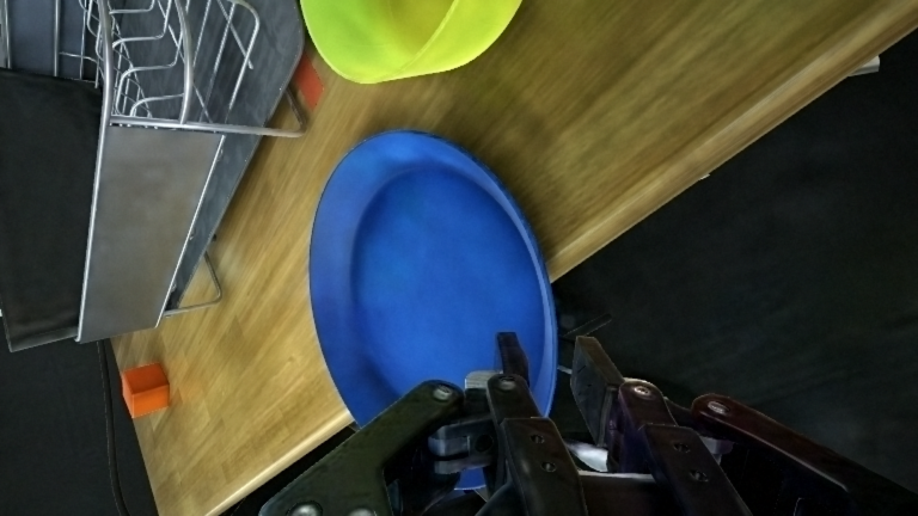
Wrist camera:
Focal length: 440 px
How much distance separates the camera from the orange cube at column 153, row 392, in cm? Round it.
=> 65
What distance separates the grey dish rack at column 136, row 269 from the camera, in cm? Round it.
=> 33
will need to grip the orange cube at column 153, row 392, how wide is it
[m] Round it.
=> 0.07
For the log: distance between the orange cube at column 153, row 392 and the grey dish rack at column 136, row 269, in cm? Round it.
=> 43
